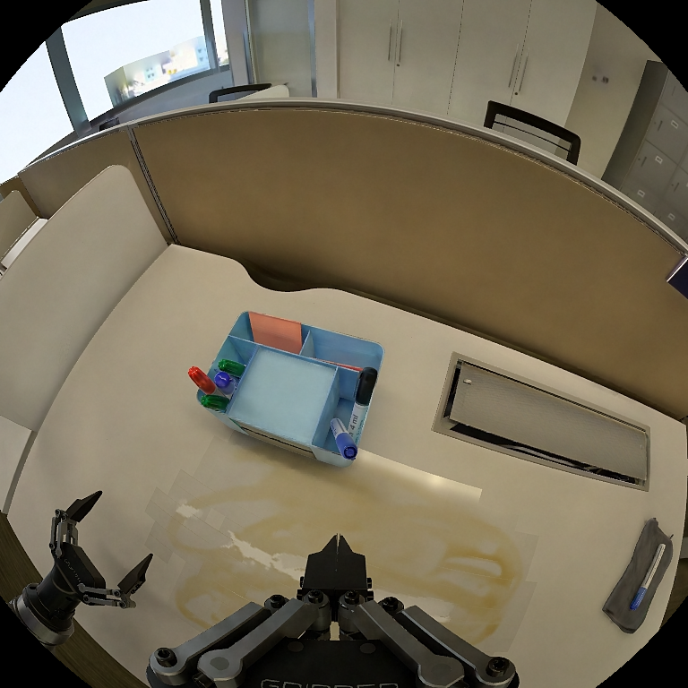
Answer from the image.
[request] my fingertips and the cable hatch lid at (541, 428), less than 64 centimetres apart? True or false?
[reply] True
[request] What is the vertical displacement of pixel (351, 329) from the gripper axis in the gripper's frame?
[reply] 17.4 centimetres up
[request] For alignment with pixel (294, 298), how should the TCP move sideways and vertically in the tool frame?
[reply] 8.6 centimetres left / 23.5 centimetres up
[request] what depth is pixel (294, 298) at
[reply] 51.6 centimetres
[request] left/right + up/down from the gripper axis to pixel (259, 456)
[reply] 11.3 centimetres left / 1.8 centimetres down
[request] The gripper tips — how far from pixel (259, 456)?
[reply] 26.2 centimetres
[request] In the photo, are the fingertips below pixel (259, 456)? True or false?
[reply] True
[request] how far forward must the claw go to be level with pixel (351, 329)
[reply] 32.0 centimetres
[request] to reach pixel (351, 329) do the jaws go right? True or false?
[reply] True
